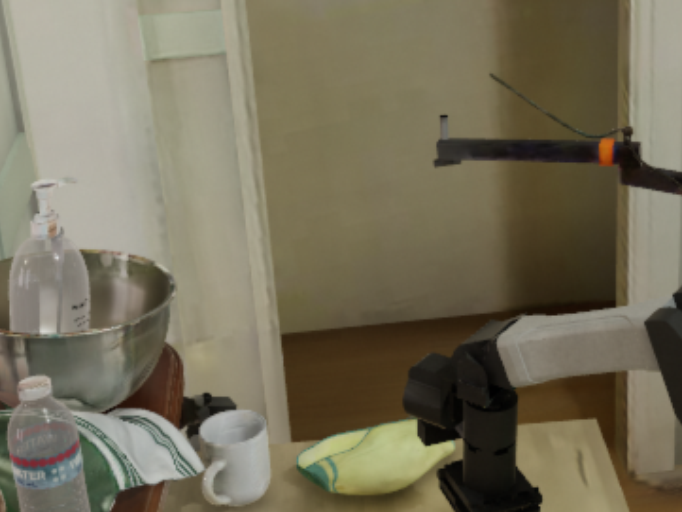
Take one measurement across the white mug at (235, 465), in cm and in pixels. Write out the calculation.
Actual size ≈ 11.8 cm
Edges: (231, 410), (238, 506)
Size in the image = √((238 − 231)² + (506 − 410)²) = 96 px
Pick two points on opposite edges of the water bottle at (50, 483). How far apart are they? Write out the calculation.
Actual size ≈ 6.1 cm
Edges: (17, 490), (84, 478)
Size in the image = √((84 − 17)² + (490 − 478)²) = 68 px
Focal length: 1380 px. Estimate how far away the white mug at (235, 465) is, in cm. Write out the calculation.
Distance from the camera = focal length × actual size ÷ size in the image = 1380 × 11.8 ÷ 96 = 169.6 cm
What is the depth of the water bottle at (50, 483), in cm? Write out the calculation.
Distance from the camera = focal length × actual size ÷ size in the image = 1380 × 6.1 ÷ 68 = 123.8 cm
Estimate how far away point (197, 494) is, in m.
1.712
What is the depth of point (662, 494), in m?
3.265
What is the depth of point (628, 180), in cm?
167.1
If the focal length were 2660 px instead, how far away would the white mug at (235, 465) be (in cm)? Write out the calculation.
Distance from the camera = focal length × actual size ÷ size in the image = 2660 × 11.8 ÷ 96 = 327.0 cm
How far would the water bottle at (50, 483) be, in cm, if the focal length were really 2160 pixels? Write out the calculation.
Distance from the camera = focal length × actual size ÷ size in the image = 2160 × 6.1 ÷ 68 = 193.8 cm
